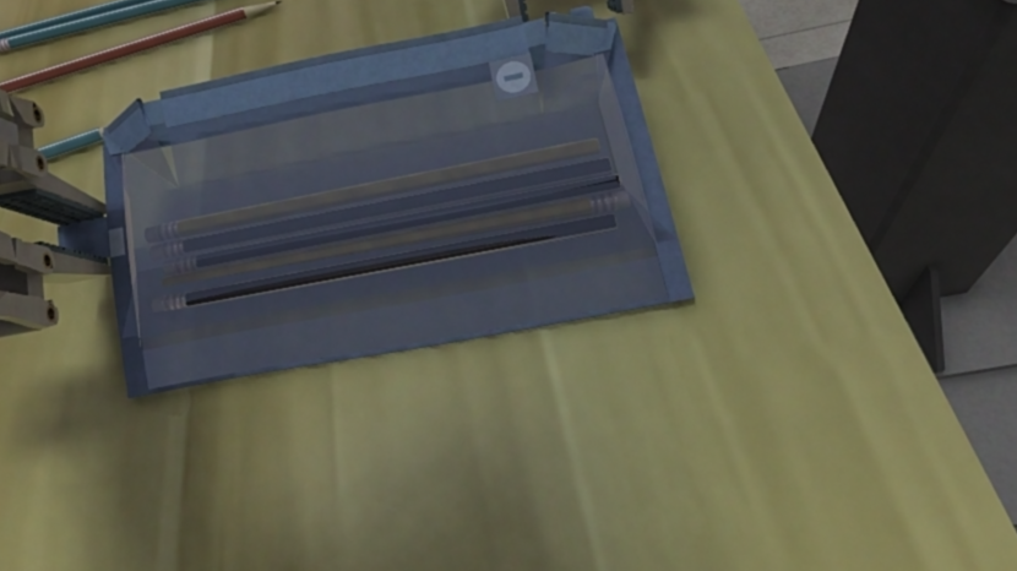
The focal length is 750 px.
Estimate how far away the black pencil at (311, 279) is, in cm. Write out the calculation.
Real span ≈ 15.4 cm
Edges: (176, 304), (557, 235)
Span in the image = √((557 − 176)² + (304 − 235)²) = 387 px
Depth = focal length × real span / span in the image = 750 × 15.4 / 387 = 29.8 cm
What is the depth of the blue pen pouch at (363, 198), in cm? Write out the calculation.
Real span ≈ 12.0 cm
Edges: (336, 52), (392, 352)
Span in the image = √((392 − 336)² + (352 − 52)²) = 305 px
Depth = focal length × real span / span in the image = 750 × 12.0 / 305 = 29.5 cm
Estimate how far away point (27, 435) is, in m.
0.310
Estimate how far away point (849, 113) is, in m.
0.581
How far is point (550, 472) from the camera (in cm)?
26.1
